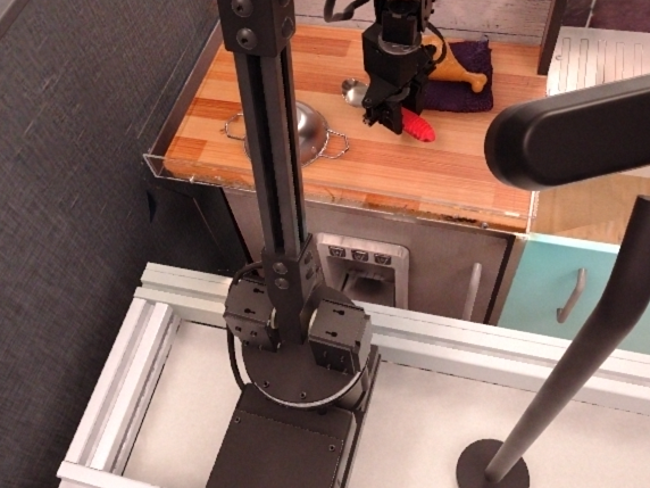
Question: Need depth of the spoon at (422, 126) from the camera.
[A] 616 mm
[B] 1047 mm
[C] 1779 mm
[D] 3024 mm
Answer: A

Question: point (183, 375) vs point (193, 239), which is further away
[A] point (183, 375)
[B] point (193, 239)
Answer: B

Question: Can you tell how far point (94, 412) is from the camera?
[A] 107 mm
[B] 545 mm
[C] 317 mm
[D] 184 mm
Answer: B

